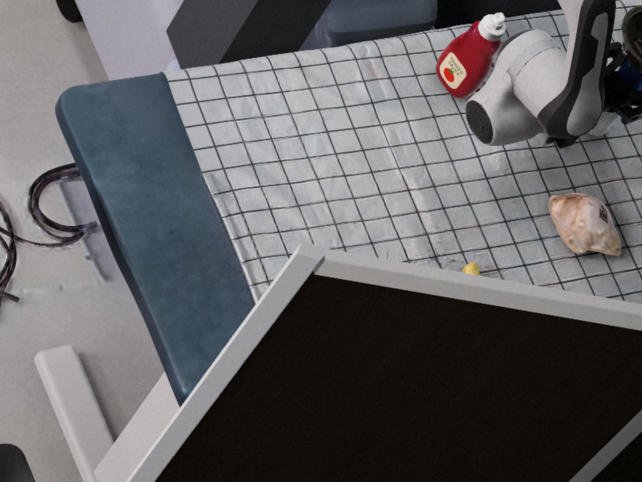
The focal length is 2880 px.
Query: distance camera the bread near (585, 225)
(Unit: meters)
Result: 4.32
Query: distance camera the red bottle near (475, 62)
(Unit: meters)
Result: 4.32
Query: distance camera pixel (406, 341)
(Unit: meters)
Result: 2.97
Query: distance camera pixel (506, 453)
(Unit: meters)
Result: 3.19
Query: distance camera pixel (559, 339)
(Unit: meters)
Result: 2.97
